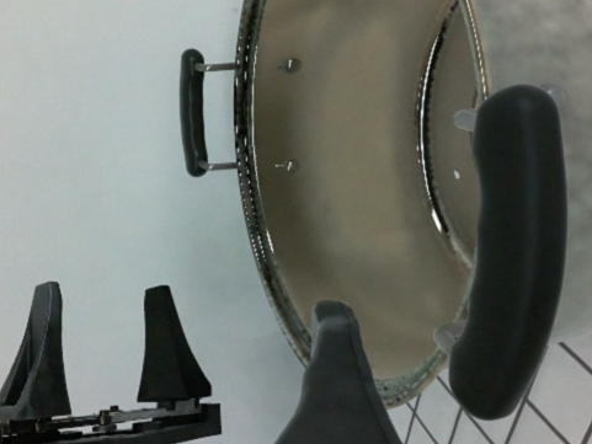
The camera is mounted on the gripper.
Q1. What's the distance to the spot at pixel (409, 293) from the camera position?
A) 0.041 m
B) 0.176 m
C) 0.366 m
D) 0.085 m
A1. C

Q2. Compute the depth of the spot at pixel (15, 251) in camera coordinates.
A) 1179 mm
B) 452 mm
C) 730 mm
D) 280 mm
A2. B

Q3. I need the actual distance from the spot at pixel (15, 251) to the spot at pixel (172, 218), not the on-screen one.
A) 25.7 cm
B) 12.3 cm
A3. B

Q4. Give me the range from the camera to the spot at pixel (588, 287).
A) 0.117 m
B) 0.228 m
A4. B

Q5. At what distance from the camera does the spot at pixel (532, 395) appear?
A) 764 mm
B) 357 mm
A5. B

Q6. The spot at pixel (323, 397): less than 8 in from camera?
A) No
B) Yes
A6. B

